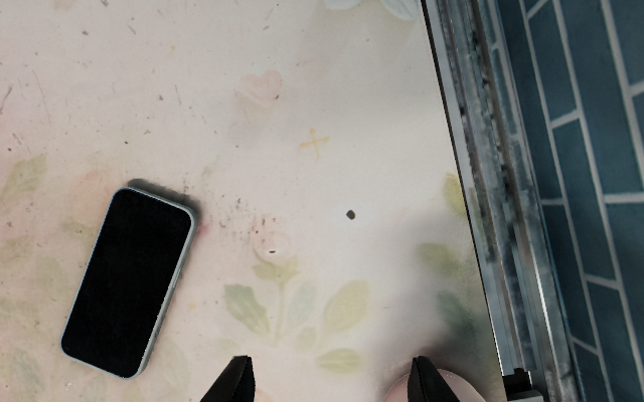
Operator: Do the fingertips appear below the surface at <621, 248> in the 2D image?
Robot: yes
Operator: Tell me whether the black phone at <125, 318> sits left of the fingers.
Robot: yes
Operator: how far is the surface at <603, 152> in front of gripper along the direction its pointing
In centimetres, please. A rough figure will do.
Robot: 17 centimetres
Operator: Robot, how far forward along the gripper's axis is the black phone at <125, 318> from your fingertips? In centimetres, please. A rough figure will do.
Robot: 14 centimetres
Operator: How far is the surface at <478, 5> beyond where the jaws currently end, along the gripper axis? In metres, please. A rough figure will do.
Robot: 0.32 metres
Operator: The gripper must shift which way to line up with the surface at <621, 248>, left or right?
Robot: right
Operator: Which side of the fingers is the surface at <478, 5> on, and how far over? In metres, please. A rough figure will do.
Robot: 0.14 metres to the right
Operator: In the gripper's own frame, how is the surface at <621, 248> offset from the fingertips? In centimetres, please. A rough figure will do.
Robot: 19 centimetres to the right, 6 centimetres down, 14 centimetres forward
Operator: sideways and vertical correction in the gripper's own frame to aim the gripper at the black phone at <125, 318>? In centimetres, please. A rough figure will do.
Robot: 17 centimetres to the left, 14 centimetres down
